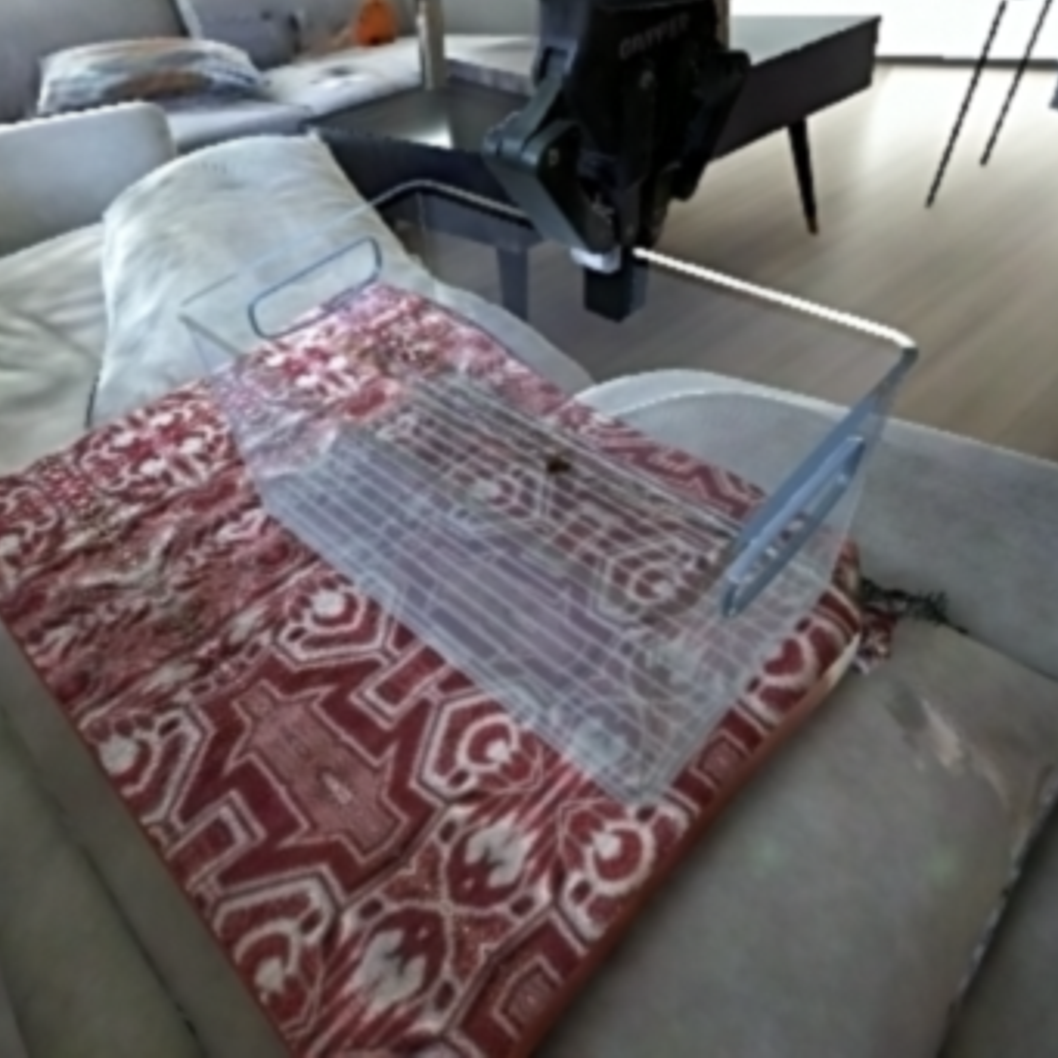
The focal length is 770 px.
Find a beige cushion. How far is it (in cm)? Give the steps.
Location: (885, 860)
Opposite edges: (726, 806), (963, 995)
Size in pixels = √((963 − 726)² + (995 − 806)²) = 303 px
True size ≈ 10.6 cm
Depth = focal length × true size ÷ size in pixels = 770 × 10.6 ÷ 303 = 26.9 cm
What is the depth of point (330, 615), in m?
0.361
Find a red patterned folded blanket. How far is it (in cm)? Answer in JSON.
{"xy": [389, 798], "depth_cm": 29.1}
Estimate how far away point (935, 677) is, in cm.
33.8
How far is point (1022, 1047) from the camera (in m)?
0.293
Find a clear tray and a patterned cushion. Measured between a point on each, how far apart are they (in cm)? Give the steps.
Clear tray: pixel (594, 491), depth ≈ 39.0 cm
Patterned cushion: pixel (209, 63), depth ≈ 169.4 cm
Offset across the image ≈ 107.1 cm
Depth offset = 169.4 − 39.0 = 130.4 cm
Distance = √(offset across the image² + depth offset²) = √(107.1² + 130.4²) = 168.7 cm
